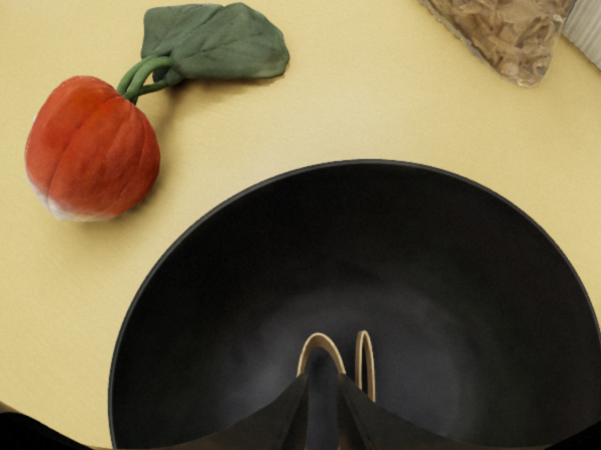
(1) Which is farther away in this picture, the tan band seen at column 323, row 343 or the point at column 595, row 280?
Solution: The point at column 595, row 280
(2) How far is the tan band seen at column 323, row 343 from the red radish seen at column 94, row 133? Round it.
Solution: 14 centimetres
(3) please estimate depth for the red radish seen at column 94, row 133
Round it.
Solution: 13 centimetres
(4) How far is the point at column 440, row 108 from the point at column 194, row 404? Round it.
Solution: 22 centimetres
(5) So is the point at column 194, row 404 further from the camera than 20 centimetres, would you say? Reply YES or NO.
Solution: NO
